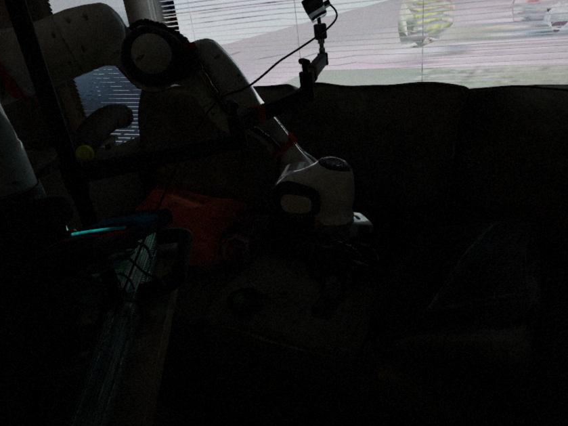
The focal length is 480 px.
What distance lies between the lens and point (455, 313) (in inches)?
39.57

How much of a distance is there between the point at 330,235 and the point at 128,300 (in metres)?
0.449

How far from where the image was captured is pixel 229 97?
93.7 centimetres

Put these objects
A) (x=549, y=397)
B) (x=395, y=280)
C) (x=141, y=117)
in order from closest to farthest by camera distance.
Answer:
(x=549, y=397), (x=395, y=280), (x=141, y=117)

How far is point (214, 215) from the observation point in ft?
5.061

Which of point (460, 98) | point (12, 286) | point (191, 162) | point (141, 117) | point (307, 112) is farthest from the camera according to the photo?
point (141, 117)

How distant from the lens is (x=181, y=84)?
0.954 m

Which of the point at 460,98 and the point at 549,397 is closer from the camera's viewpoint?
the point at 549,397

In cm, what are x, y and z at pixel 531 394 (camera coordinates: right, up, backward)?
(49.5, -36.2, -92.4)

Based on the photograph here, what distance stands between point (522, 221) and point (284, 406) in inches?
31.00

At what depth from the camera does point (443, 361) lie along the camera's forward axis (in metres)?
0.984

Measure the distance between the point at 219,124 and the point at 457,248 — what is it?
67.7cm

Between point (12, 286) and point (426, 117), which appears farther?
point (426, 117)

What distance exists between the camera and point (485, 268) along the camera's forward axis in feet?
3.559

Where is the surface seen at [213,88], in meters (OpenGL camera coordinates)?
(-0.133, 0.235, -0.911)

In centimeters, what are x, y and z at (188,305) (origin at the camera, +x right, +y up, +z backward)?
(-27.6, -26.7, -137.7)

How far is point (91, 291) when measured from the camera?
0.897 m

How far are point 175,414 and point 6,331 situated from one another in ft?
3.472

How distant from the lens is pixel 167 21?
2207 millimetres

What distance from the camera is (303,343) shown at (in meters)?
1.141

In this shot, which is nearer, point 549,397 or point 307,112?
point 549,397

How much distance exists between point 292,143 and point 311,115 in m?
0.532

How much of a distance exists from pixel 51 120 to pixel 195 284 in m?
0.852
